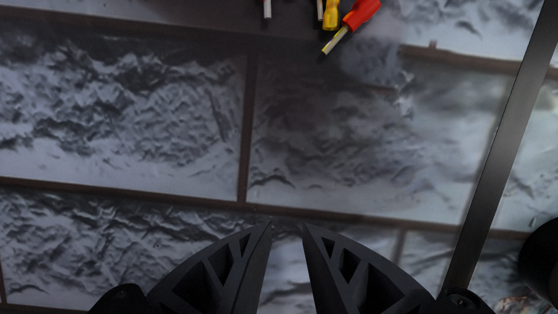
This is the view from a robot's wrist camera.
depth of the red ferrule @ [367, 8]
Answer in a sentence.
Its depth is about 12.1 centimetres.
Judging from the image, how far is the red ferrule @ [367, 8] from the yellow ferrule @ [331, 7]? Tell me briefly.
Roughly 1.6 centimetres.
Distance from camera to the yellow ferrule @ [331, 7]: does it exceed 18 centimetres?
No.
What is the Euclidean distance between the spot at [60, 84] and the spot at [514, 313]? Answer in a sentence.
I get 30.7 centimetres.
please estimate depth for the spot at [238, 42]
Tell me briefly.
13.5 centimetres or so.
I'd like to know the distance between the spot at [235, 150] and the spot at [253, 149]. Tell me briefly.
~1.0 centimetres
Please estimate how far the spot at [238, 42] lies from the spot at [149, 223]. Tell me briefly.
Around 11.8 centimetres.
